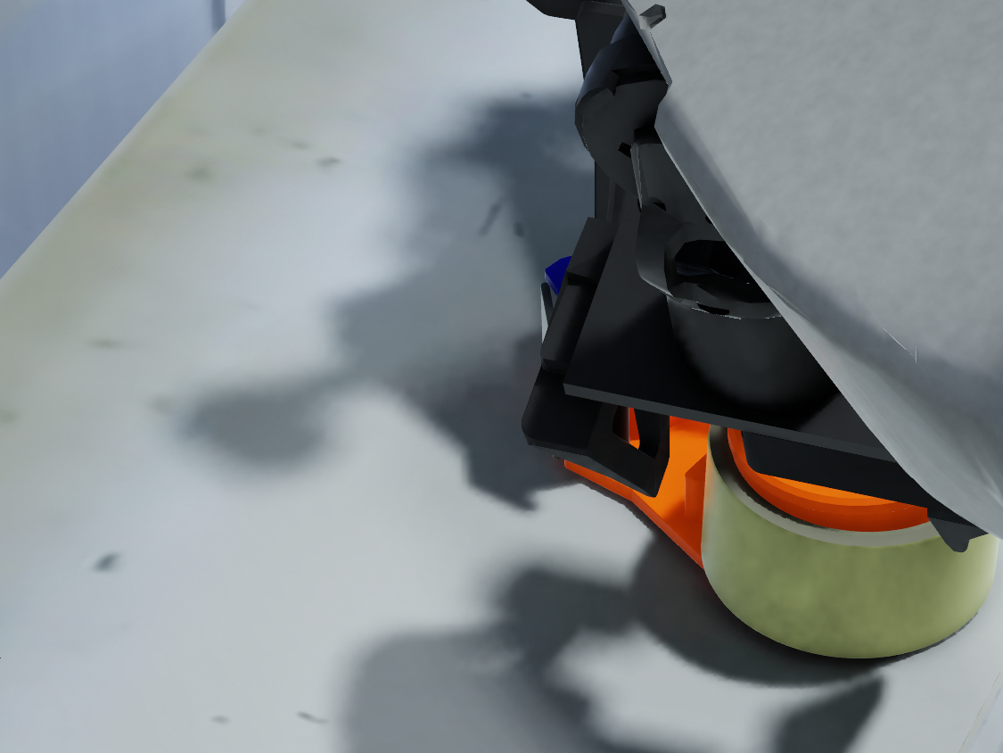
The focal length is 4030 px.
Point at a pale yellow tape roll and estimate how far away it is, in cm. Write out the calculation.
Location: (785, 573)
Endpoints: (702, 514), (967, 621)
Apparent span = sqrt((967 - 702)^2 + (621 - 514)^2) = 286 px
True span: about 8.4 cm
Distance = focal length * true span / apparent span = 4030 * 8.4 / 286 = 118.4 cm
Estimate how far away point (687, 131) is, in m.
0.90
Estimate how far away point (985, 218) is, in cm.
84.7
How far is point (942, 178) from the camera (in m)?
0.86
